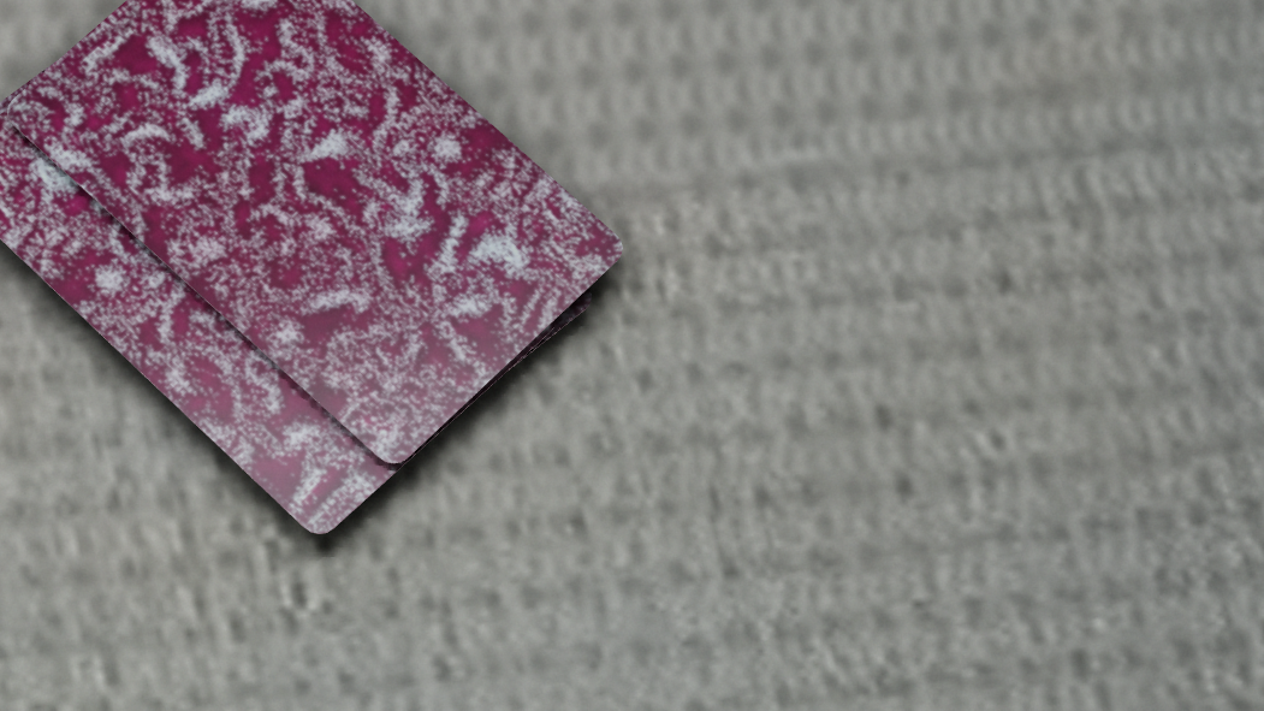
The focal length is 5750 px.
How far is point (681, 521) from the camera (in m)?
0.91
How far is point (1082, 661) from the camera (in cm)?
90.3
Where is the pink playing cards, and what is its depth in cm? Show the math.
Location: (227, 171)
Edges: (121, 4), (511, 359)
Span in the image = √((511 - 121)² + (359 - 4)²) = 527 px
Physical span ≈ 8.6 cm
Depth = focal length · physical span / span in the image = 5750 · 8.6 / 527 = 93.8 cm
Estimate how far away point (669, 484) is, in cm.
90.7
